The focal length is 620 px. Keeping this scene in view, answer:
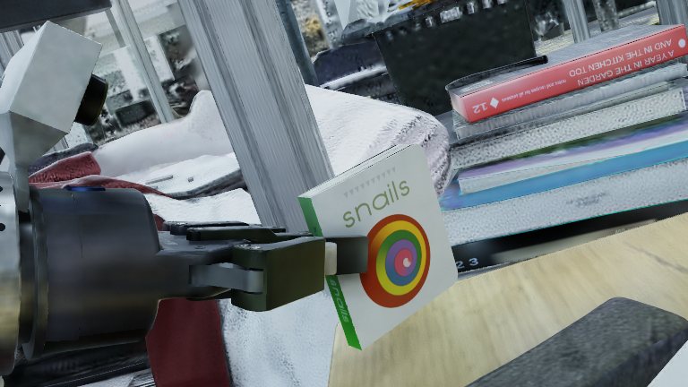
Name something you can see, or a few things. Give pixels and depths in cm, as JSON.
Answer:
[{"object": "stacked book", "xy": [652, 169], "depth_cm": 53.7}, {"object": "white board book", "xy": [408, 220], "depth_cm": 39.0}]

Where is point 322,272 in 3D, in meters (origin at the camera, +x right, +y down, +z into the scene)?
(-0.011, 0.040, 0.314)

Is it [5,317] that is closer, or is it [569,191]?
[5,317]

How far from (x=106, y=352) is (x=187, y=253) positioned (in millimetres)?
503

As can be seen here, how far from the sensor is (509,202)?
1.924ft

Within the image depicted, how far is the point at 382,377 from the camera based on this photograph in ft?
1.324

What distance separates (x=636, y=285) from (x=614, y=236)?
0.269 feet

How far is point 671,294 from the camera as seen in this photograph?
38.0cm

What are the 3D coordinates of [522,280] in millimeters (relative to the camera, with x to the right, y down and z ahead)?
(132, 65, 463)

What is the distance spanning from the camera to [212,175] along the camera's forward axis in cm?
80.1

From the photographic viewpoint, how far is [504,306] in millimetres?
436

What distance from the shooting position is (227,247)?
0.969 ft

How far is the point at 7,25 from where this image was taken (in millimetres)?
437

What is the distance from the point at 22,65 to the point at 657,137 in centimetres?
55.9

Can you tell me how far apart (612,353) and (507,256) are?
333 mm

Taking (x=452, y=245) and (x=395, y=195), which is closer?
(x=395, y=195)

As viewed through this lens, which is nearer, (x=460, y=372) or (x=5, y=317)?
(x=5, y=317)

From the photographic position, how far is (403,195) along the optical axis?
386 mm
